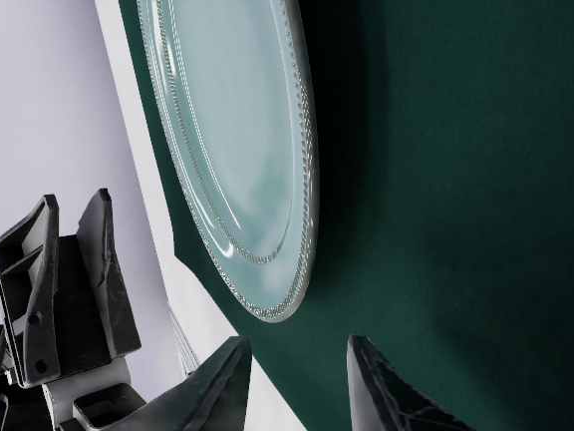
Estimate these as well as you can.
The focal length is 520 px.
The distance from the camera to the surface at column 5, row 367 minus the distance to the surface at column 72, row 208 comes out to -36.5 cm.
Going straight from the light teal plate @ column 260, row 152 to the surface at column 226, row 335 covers 29.3 cm.
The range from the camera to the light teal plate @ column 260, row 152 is 21.9 cm.
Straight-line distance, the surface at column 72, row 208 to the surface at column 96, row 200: 50.2 cm.
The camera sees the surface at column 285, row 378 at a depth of 28.6 cm.
